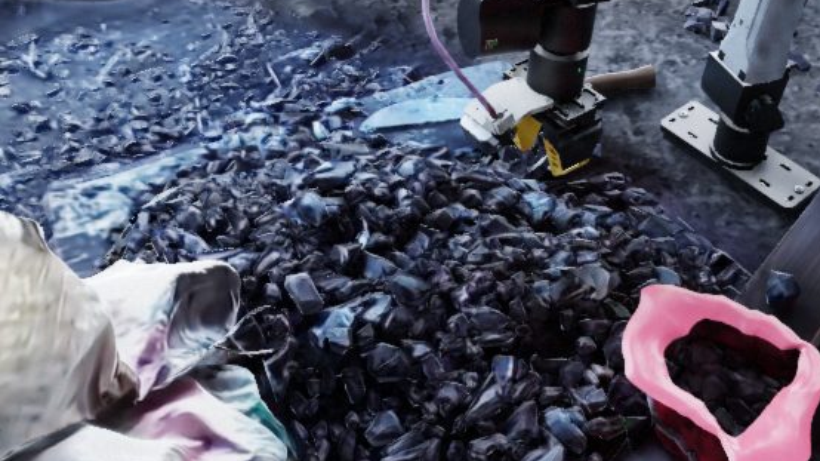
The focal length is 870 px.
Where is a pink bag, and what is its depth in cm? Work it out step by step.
Pixel: (721, 457)
Opposite edges: (621, 348), (810, 426)
Size in pixels = sqrt((810 - 621)^2 + (426 - 348)^2) = 204 px
Real size: about 15.6 cm
Distance from the camera = focal length * real size / size in pixels = 870 * 15.6 / 204 = 66.5 cm
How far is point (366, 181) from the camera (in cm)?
92.1
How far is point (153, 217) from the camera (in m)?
0.96
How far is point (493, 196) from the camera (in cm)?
96.4
